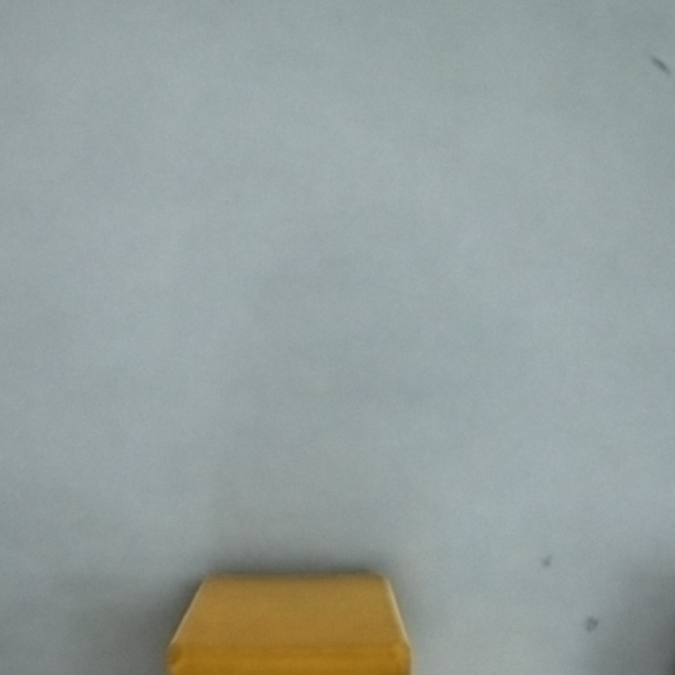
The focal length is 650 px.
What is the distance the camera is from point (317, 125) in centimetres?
16.1

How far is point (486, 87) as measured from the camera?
163 millimetres

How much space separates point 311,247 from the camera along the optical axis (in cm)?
16.0

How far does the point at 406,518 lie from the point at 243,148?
103mm

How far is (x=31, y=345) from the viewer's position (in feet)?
0.51

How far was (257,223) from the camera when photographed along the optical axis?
0.16m

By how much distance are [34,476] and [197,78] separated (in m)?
0.11

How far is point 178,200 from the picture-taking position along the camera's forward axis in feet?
0.52

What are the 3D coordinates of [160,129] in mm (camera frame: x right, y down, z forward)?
(-45, -56, 160)

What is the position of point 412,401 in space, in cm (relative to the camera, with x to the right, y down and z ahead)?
(1.8, 1.6, 15.9)

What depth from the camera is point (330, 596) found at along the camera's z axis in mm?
138

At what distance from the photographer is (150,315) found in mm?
158

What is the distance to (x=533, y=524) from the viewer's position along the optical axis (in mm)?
158

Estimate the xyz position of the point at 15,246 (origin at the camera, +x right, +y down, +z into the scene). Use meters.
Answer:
(-0.085, -0.027, 0.158)
